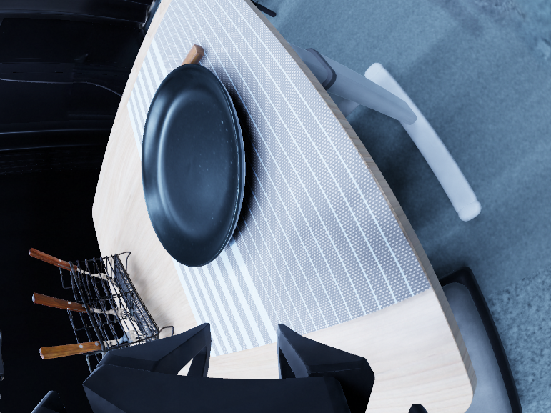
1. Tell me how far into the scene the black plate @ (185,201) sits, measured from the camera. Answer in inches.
12.6
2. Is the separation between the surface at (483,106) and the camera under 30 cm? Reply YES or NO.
NO
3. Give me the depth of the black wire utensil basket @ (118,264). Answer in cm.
49.3
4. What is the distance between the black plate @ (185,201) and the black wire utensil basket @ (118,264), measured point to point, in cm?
28.5
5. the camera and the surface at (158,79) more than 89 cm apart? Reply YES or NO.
NO
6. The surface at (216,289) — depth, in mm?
312
